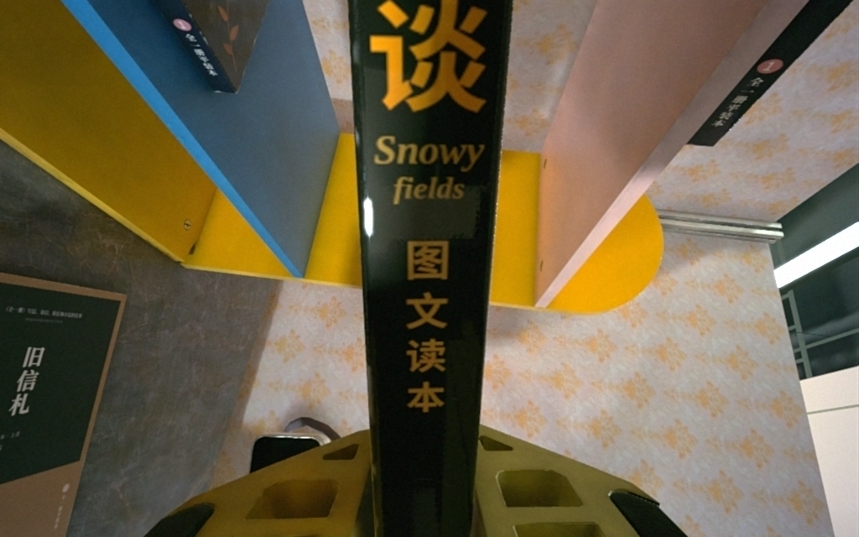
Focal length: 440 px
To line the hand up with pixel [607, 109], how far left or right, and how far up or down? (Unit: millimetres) The offset is 130 mm to the right and 50 mm up.
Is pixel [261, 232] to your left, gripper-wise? Yes
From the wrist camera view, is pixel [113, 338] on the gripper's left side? Yes
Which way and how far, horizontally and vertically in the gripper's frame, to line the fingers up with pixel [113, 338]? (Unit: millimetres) To center pixel [113, 338] on the tool axis, the gripper moves 268 mm to the left and 142 mm down.
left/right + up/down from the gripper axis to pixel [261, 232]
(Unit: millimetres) In the gripper's frame, pointing the fingers straight at pixel [261, 232] calls for a shift of 133 mm to the left and 52 mm down.
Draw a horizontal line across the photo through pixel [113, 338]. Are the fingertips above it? No.
